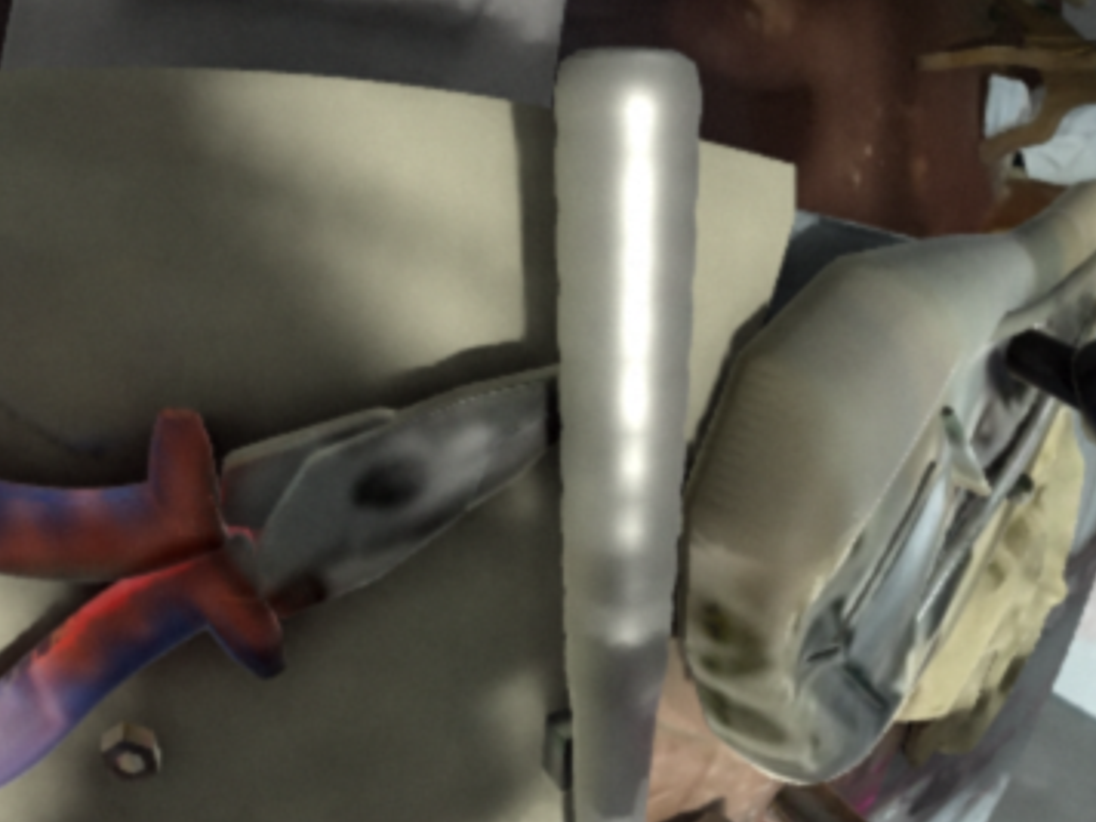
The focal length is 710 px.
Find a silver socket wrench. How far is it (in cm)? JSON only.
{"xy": [635, 161], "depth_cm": 7.3}
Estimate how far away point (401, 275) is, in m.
0.10
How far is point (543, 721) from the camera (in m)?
0.14
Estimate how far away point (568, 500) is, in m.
0.10
